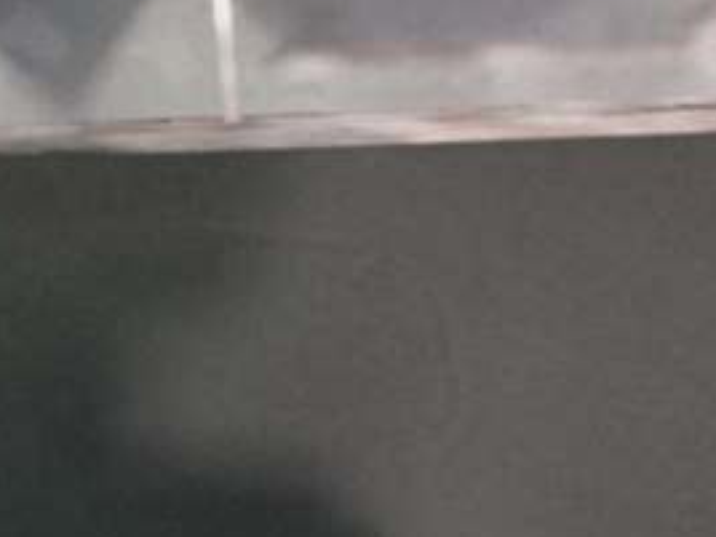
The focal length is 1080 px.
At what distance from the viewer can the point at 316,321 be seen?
125 mm

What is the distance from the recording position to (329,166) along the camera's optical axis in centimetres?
12.0

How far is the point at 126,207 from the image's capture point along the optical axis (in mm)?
124

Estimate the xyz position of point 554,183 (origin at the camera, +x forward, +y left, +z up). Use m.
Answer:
(0.117, -0.022, 0.009)

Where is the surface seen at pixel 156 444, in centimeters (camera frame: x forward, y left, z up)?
(13.2, 2.4, -2.2)

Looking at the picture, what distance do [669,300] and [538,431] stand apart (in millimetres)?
22

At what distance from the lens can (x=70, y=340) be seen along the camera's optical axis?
0.13 meters

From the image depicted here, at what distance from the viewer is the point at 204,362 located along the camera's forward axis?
5.03 inches

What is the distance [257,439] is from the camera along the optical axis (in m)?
0.13

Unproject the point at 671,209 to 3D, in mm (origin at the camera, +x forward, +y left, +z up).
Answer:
(116, -34, 6)

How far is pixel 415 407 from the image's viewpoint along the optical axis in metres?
0.13

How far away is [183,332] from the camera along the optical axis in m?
0.13

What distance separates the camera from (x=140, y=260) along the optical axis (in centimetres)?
12.5
